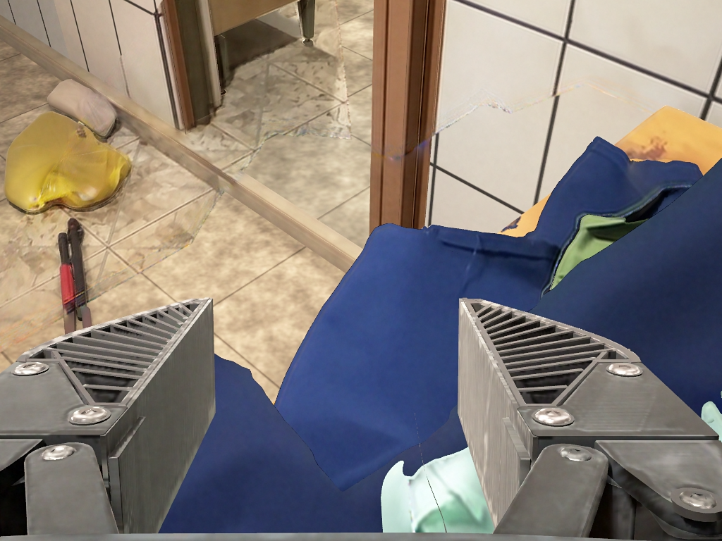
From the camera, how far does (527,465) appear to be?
10.0 centimetres

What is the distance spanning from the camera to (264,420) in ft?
1.194

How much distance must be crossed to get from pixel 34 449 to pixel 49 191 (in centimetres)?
197.4

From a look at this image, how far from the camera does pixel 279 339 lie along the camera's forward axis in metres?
1.633

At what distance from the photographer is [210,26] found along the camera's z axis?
1.993m

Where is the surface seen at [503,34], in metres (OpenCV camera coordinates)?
(0.216, -0.357, 1.190)

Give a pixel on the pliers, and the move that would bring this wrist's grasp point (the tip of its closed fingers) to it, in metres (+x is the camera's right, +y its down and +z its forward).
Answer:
(77, 284), offset (-0.617, 0.015, 1.550)

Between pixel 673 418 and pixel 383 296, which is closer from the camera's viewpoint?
pixel 673 418

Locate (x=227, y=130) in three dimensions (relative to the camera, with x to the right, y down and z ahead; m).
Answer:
(-0.357, -0.374, 2.097)

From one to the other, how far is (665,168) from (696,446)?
59.8 centimetres

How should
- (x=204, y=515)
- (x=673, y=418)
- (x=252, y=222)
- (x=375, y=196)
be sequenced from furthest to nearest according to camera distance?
(x=252, y=222), (x=375, y=196), (x=204, y=515), (x=673, y=418)

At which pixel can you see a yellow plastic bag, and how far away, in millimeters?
(80, 172), 1949 millimeters

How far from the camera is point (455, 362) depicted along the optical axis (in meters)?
0.452

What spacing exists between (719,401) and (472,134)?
1027 millimetres

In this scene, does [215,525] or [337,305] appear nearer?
[215,525]

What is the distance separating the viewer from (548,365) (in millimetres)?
125

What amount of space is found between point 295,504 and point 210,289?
143.1 centimetres

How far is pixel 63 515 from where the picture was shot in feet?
0.256

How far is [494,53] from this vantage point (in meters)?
1.219
